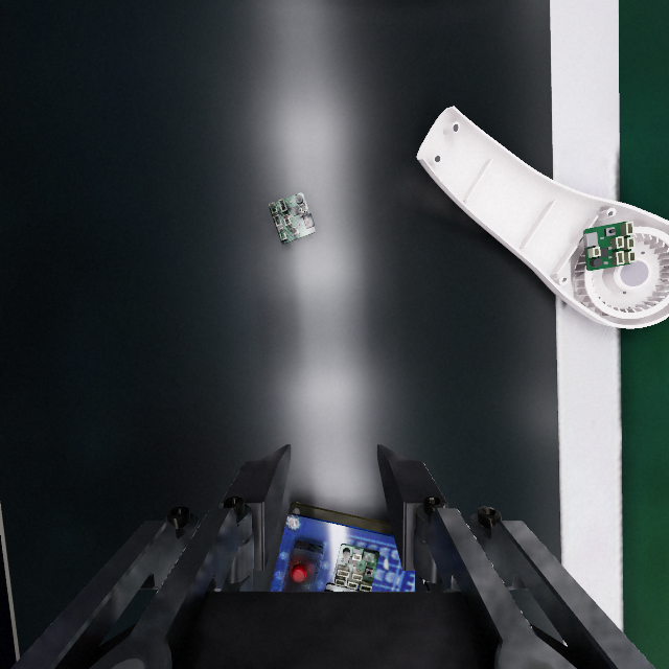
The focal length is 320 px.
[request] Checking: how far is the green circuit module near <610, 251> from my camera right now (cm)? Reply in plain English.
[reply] Roughly 18.1cm.
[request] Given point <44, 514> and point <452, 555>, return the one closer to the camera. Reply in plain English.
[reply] Point <452, 555>, by the look of it.
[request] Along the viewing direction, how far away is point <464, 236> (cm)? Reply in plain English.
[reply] Somewhere near 20.0cm.
